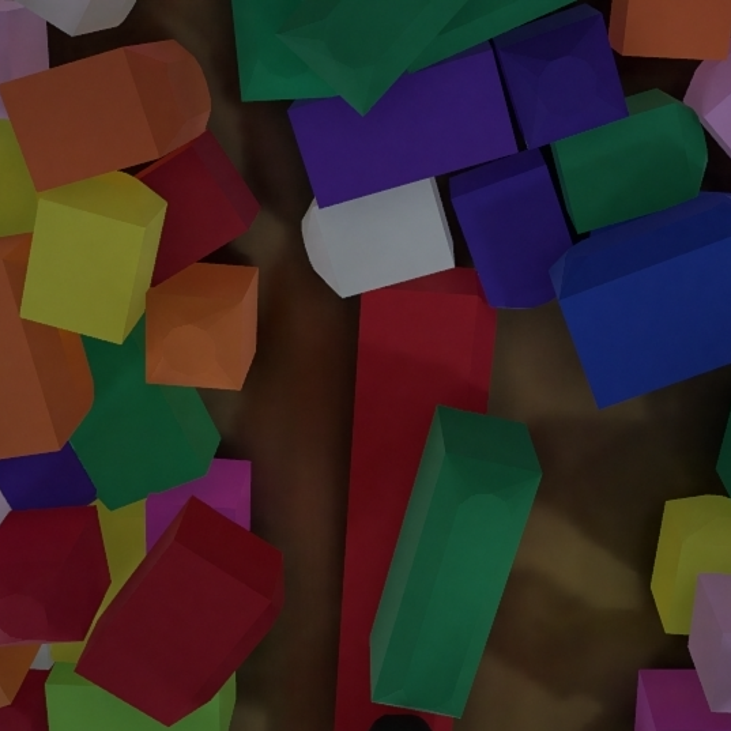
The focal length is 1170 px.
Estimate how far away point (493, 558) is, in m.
0.093
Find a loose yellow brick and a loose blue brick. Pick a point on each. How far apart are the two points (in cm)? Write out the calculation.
Loose yellow brick: at (78, 240), depth ≈ 8.7 cm
Loose blue brick: at (701, 286), depth ≈ 8.7 cm
Offset in the image plane ≈ 4.7 cm
Depth offset = 8.7 − 8.7 = 0.0 cm
Total distance = √(offset in the image plane² + depth offset²) = √(4.7² + 0.0²) = 4.7 cm
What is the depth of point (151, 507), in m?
0.102
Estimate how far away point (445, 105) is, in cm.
8.9
